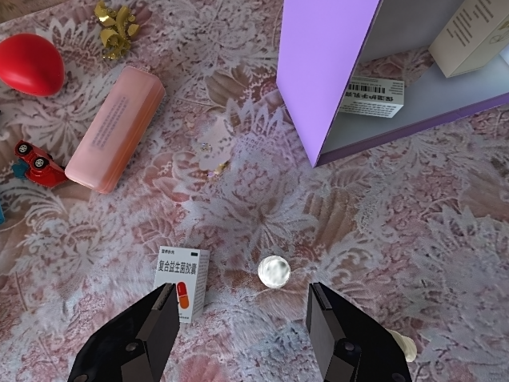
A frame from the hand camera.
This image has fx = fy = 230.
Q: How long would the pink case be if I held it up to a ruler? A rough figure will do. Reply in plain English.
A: I'd say 15 cm.
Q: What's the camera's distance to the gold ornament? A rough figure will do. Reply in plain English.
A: 30 cm, roughly.
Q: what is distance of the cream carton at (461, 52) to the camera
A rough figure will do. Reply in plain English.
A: 27 cm from the camera.
